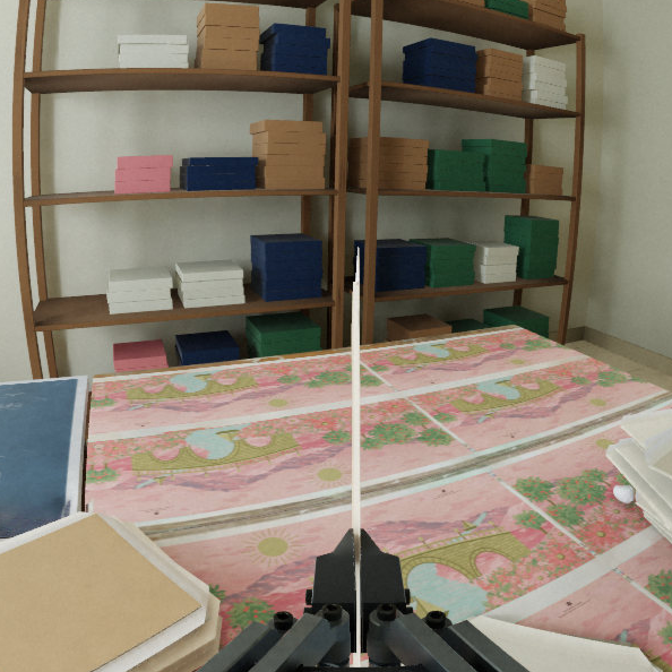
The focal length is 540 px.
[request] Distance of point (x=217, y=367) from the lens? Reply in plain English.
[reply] Point (x=217, y=367) lies at roughly 1046 mm from the camera.
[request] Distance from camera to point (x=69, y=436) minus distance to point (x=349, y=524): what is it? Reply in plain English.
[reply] Taking point (x=349, y=524) as the reference, point (x=69, y=436) is farther away by 152 mm.
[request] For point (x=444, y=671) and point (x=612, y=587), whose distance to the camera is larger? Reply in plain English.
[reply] Checking point (x=444, y=671) against point (x=612, y=587), the farther from the camera turns out to be point (x=612, y=587).
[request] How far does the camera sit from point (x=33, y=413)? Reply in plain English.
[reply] The distance between the camera and point (x=33, y=413) comes out to 801 mm.
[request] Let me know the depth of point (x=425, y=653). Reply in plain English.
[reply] The range from the camera to point (x=425, y=653) is 107 mm.
